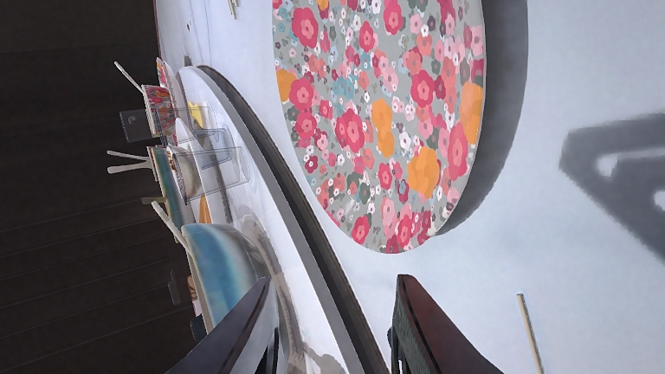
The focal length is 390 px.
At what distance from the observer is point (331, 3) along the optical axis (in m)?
0.248

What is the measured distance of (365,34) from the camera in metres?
0.222

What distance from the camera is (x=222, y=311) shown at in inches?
15.00

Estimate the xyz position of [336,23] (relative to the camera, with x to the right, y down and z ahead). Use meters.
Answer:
(0.002, -0.103, 0.248)

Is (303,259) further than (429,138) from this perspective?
Yes

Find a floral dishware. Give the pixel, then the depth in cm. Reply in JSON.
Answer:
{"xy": [166, 74], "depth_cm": 78.0}

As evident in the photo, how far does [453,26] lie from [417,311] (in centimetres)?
12.2

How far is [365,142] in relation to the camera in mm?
250

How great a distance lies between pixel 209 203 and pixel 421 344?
57.6 centimetres

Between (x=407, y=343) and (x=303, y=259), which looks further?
(x=303, y=259)

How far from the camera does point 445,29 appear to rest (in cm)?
16.3

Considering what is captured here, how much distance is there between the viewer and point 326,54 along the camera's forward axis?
0.885 feet

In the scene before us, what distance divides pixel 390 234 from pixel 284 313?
0.909ft

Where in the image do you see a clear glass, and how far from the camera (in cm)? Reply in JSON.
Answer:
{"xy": [201, 183], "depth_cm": 41.1}

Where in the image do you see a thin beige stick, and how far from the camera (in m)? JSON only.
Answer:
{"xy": [530, 333], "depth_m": 0.171}

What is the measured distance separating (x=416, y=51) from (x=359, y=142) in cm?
8.1

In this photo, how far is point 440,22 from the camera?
166 millimetres

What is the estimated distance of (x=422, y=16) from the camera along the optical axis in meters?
0.178

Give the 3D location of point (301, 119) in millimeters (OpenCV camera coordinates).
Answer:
(-25, -54, 312)

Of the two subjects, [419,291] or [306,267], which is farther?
[306,267]
